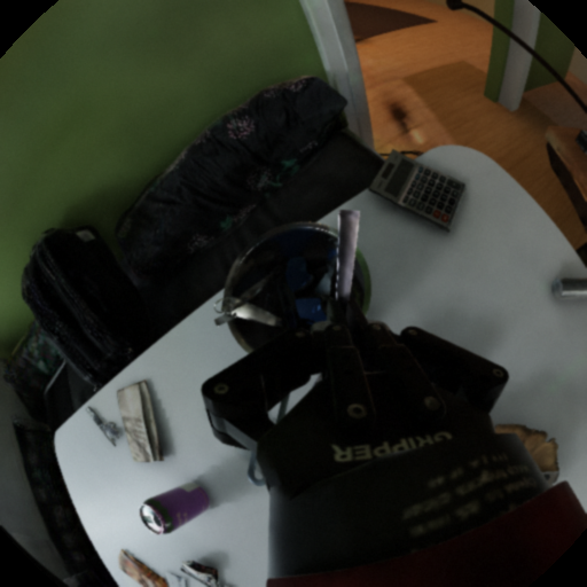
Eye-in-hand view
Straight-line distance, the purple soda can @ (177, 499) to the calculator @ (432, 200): 620 mm.
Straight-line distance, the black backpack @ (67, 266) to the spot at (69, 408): 906 mm.
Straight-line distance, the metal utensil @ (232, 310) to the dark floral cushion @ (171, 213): 527 mm.
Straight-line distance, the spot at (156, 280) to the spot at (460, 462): 927 mm.
